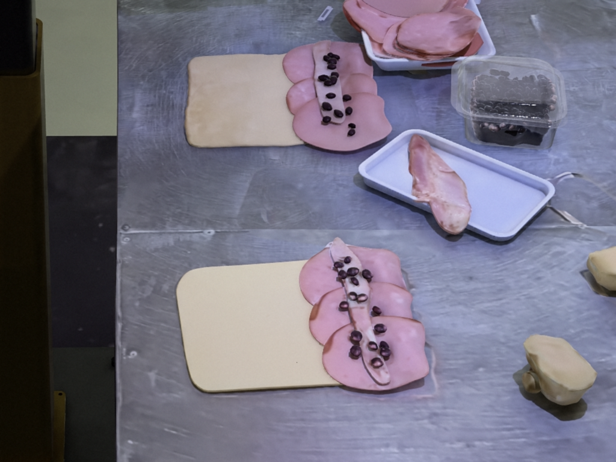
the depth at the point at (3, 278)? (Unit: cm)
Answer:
Its depth is about 355 centimetres.
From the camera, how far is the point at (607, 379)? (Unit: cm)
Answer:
It's 268 centimetres away.
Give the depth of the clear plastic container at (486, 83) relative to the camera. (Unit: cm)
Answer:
302 centimetres from the camera.
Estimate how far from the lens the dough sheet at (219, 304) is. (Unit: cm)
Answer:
Roughly 275 centimetres from the viewpoint.
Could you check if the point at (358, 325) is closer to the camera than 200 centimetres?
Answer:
no
